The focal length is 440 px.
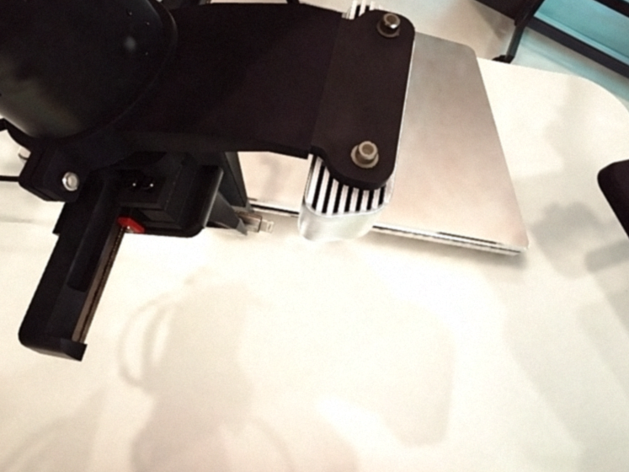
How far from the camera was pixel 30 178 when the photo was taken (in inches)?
4.93

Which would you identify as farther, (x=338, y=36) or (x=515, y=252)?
(x=515, y=252)

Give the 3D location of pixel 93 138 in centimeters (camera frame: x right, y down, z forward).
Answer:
(-6.4, -2.8, 12.5)

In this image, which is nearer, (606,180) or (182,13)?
(182,13)

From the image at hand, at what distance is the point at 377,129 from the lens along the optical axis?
0.119 meters

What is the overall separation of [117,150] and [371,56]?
8.0 centimetres

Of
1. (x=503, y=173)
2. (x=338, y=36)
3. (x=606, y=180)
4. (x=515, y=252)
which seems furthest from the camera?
(x=503, y=173)

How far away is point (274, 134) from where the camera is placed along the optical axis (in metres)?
0.114

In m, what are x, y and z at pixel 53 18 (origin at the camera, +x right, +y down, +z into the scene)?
(-0.062, -0.051, 0.102)

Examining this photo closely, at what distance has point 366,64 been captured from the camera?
126mm

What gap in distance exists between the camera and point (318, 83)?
0.122m

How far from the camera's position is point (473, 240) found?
296mm

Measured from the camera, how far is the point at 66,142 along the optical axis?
0.415 ft

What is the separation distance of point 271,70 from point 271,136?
22 mm

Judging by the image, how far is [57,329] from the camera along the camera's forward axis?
130mm

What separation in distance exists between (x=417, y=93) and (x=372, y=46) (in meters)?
0.251

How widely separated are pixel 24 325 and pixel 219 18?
0.358 feet
